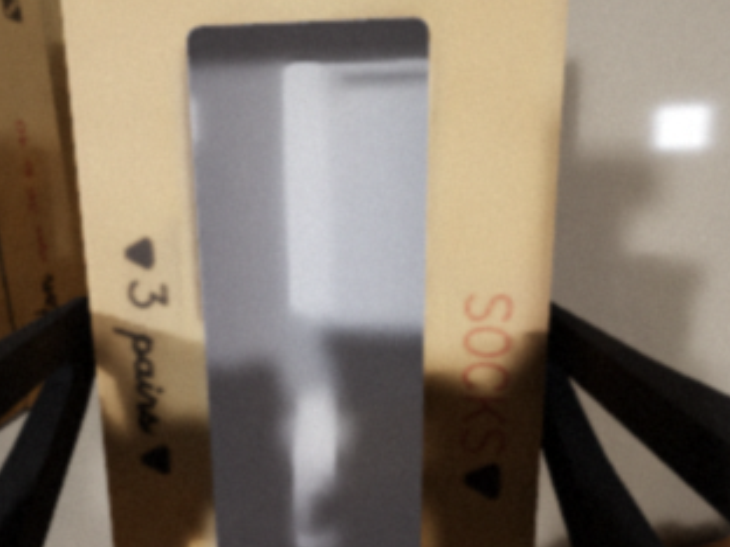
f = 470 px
Input: Straight-line distance, point 602,160 to point 99,248?
A: 8.5 in
B: 2.9 in
C: 1.7 in
D: 5.0 in
Output: A: 8.5 in
Input: distance from camera to point 625,284?
A: 9.4 in
B: 14.4 in
Output: A: 9.4 in
Input: Pick the farther one: point 1,118 or point 99,248.
A: point 99,248
B: point 1,118
Output: B: point 1,118
